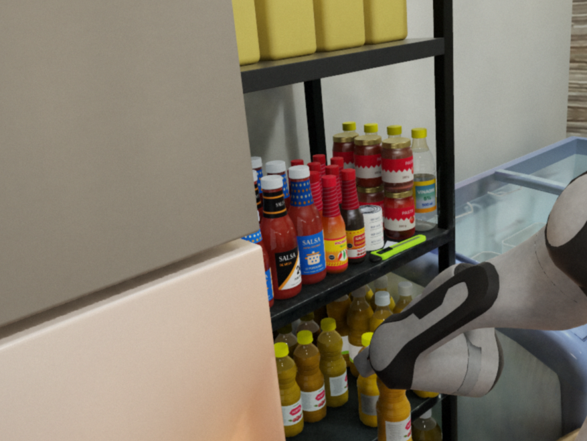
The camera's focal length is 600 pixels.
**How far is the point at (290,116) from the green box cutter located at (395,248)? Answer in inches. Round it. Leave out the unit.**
20

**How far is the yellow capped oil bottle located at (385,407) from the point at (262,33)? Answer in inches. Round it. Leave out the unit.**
27

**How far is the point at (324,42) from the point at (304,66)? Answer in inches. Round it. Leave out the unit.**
6

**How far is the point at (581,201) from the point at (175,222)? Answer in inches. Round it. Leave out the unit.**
13

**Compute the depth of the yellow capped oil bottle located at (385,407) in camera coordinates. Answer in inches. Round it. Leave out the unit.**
42

